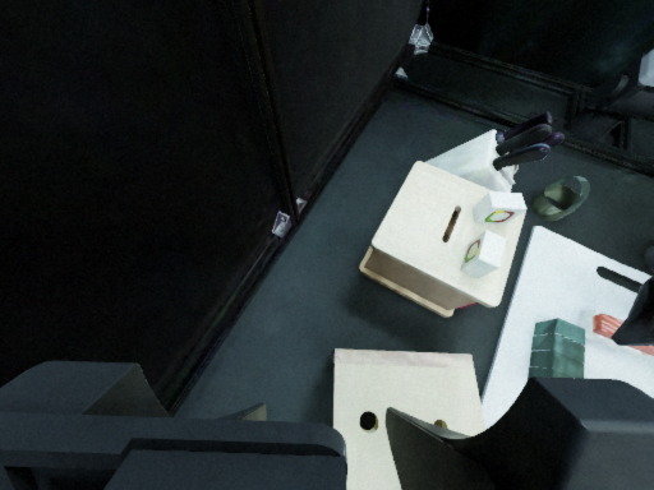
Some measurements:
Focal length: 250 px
**Guess how far the dark green seaweed roll near (553,326) is from the lens.**
32.1 centimeters

**I'd like the distance from the camera to the wooden box near (431,223).**
30.1 centimeters

**Estimate the real-world distance between the dark green seaweed roll near (553,326) and the green handled ring near (538,200).**
22.4 centimeters

**Of the two, the toy kitchen knife near (535,137) and pixel (328,96), which one is farther back?**
Pixel (328,96)

**Need depth of pixel (625,297) from the camera.**
37.0 centimeters

**What depth does the camera see the green handled ring near (538,200) at?**
42.9 centimeters

